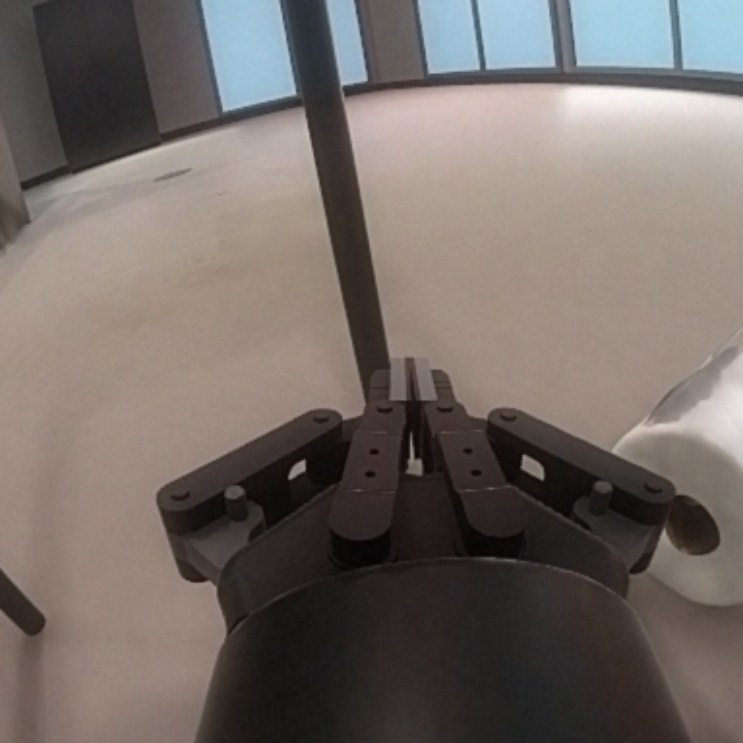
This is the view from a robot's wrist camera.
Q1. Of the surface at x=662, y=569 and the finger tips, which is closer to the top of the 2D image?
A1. The finger tips are closer to the top edge than the surface at x=662, y=569.

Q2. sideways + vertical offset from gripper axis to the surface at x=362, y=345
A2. Move 2.3 centimeters to the left and 3.4 centimeters down.

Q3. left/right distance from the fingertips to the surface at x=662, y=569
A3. 15.0 centimeters to the right.

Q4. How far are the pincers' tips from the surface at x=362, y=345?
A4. My estimate: 13.1 centimeters.

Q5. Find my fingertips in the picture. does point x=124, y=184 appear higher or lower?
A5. In the picture, point x=124, y=184 appears higher than the fingertips.

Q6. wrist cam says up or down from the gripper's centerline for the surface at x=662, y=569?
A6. Go down.

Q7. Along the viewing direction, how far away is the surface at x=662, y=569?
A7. 24.3 centimeters from the camera.

